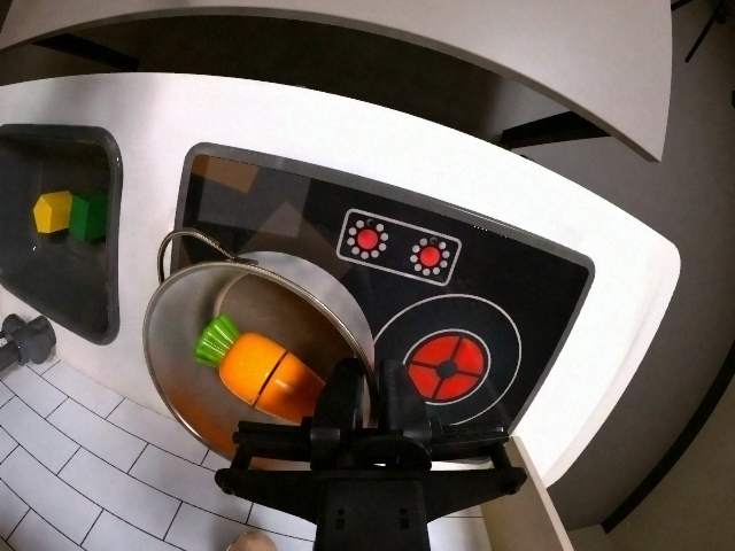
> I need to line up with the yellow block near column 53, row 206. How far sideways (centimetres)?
Best guess: 30.2 centimetres to the left.
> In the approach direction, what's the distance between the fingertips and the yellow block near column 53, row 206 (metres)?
Approx. 0.086 metres.
